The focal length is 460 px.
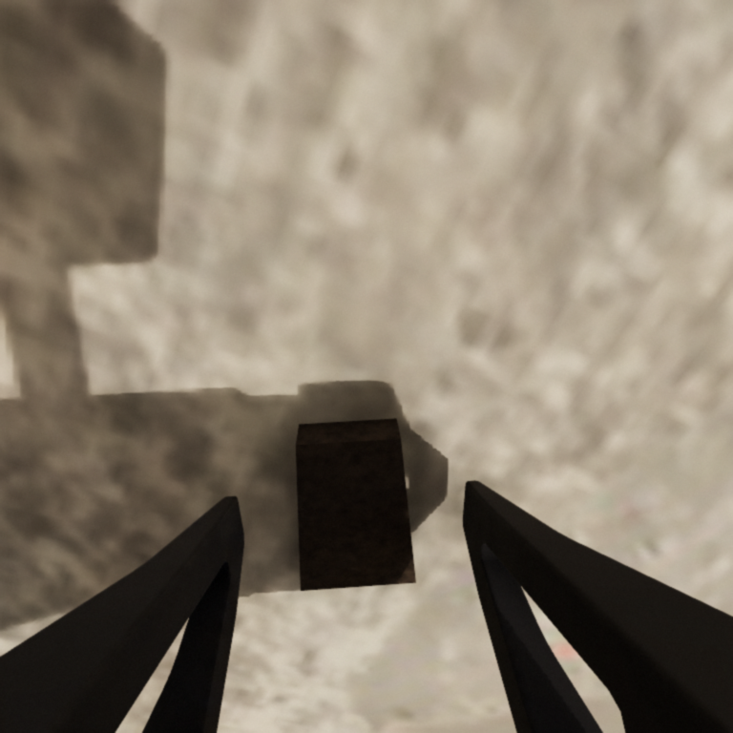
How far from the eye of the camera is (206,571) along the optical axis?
3.34 inches

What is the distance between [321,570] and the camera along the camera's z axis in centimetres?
13.0

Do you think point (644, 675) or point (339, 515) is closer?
point (644, 675)

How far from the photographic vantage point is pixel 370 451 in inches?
4.22

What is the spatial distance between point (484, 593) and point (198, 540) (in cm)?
6.2

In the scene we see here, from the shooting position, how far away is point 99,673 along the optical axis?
0.051 meters

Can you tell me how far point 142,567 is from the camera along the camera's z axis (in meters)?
0.074

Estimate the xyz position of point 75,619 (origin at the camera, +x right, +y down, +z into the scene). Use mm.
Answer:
(-38, 33, 61)

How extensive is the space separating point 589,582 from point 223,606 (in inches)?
2.77

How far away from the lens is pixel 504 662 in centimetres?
9.2

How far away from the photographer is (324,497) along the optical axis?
115 mm

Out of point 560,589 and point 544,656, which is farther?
point 544,656

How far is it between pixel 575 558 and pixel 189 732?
0.072m

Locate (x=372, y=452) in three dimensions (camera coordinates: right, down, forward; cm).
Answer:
(0.1, 2.0, 10.7)

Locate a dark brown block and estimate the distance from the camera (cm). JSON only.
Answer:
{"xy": [336, 486], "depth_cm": 11.3}

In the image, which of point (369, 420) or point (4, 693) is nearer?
point (4, 693)

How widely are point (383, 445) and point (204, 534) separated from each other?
0.137 ft

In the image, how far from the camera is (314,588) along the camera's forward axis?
0.135 metres
